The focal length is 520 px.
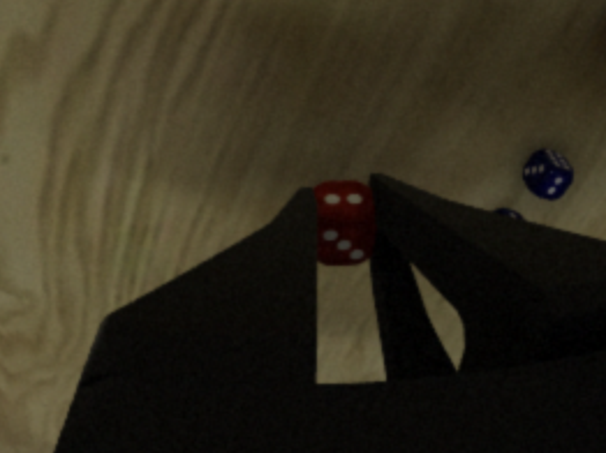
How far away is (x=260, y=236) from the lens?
2.86 inches

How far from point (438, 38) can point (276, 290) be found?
10.4cm

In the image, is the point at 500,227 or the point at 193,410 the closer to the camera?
the point at 193,410

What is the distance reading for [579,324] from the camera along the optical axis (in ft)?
0.131

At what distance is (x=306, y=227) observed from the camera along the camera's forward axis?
7.8cm

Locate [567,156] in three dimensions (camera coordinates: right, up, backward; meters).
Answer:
(0.090, 0.020, -0.160)

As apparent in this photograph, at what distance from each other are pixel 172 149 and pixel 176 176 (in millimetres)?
11

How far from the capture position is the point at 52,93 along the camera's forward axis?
0.465 feet

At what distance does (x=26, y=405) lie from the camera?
29.5 centimetres

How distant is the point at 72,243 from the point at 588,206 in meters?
0.195

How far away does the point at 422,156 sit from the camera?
6.23 inches

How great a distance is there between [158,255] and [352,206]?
0.341 feet

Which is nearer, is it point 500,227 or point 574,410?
point 574,410

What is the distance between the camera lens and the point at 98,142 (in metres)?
0.154

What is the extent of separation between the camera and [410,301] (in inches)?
3.93

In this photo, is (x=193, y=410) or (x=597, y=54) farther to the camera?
(x=597, y=54)

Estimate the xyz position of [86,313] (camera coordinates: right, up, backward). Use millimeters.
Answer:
(-94, -42, -217)

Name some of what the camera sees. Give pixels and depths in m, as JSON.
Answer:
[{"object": "blue die", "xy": [553, 172], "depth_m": 0.148}]
